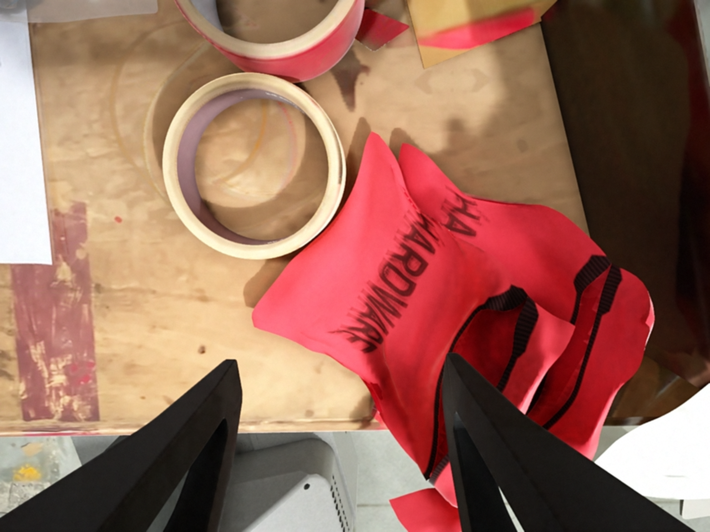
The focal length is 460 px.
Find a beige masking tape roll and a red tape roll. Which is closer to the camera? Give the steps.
Beige masking tape roll: at (212, 100), depth ≈ 23.3 cm
Red tape roll: at (282, 59), depth ≈ 20.4 cm
Comparison: 20.4 < 23.3
Closer: red tape roll
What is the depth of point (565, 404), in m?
0.212
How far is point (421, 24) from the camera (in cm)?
24.5
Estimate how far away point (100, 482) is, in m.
0.068
